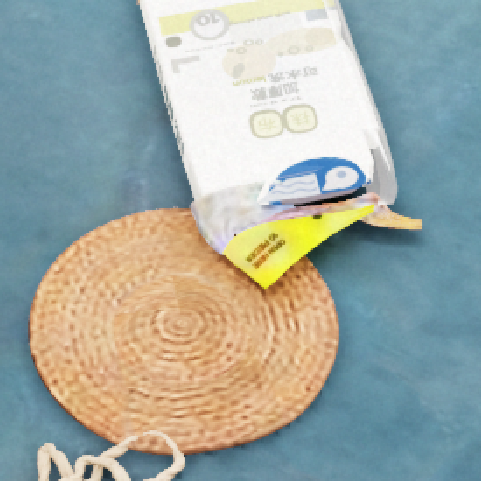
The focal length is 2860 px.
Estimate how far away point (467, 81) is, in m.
1.61
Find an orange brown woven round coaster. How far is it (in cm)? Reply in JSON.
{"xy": [144, 308], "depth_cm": 148.1}
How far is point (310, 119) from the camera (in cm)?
154.3
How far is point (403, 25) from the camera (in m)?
1.64
